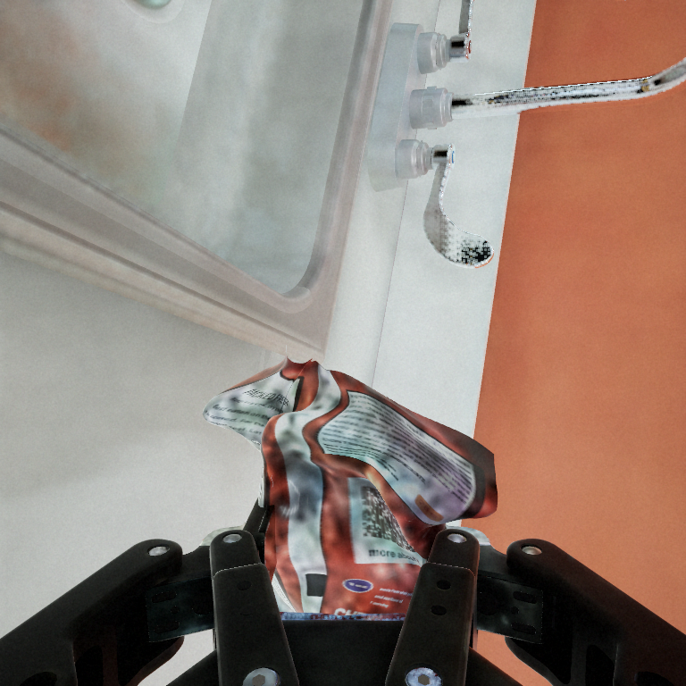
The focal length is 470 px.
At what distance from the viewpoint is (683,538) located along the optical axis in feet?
1.215

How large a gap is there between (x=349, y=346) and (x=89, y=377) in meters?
0.252

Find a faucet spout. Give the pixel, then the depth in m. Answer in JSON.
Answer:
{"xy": [493, 107], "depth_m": 0.385}

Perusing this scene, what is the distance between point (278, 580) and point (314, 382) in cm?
7.2

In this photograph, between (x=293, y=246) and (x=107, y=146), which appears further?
(x=293, y=246)

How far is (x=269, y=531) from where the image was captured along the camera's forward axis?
0.473 feet

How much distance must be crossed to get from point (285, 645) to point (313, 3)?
1.474ft

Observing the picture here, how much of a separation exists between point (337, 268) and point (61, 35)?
213mm

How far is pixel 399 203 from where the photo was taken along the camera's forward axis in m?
0.487

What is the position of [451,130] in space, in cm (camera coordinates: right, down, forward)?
(11.4, -22.3, 49.6)

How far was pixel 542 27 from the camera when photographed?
1.638 ft

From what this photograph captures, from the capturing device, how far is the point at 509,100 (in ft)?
1.240

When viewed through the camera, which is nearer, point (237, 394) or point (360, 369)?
point (237, 394)

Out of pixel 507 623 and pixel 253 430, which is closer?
pixel 507 623

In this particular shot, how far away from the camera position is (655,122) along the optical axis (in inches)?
17.29

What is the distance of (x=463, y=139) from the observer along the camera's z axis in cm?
48.9

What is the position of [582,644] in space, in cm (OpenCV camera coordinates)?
(5.1, 6.4, 10.0)

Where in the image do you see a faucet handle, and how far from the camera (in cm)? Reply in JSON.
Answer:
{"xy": [467, 255], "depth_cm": 34.6}

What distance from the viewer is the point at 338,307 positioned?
37.6cm
